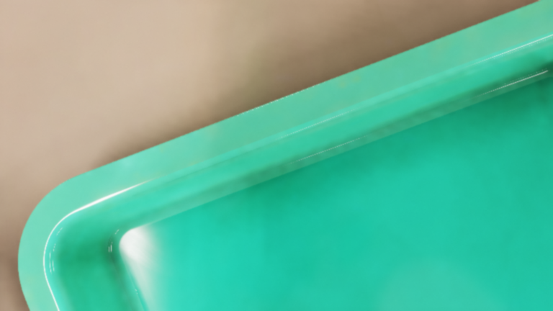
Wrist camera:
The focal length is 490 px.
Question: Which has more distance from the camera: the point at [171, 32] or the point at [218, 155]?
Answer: point at [171, 32]

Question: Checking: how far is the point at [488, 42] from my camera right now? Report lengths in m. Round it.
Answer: 0.18

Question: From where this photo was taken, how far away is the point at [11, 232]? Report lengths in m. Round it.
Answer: 0.22

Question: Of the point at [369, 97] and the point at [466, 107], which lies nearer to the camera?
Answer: point at [369, 97]

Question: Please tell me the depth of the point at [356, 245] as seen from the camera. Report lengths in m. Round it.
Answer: 0.21

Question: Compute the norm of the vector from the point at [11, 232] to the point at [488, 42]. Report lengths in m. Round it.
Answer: 0.21

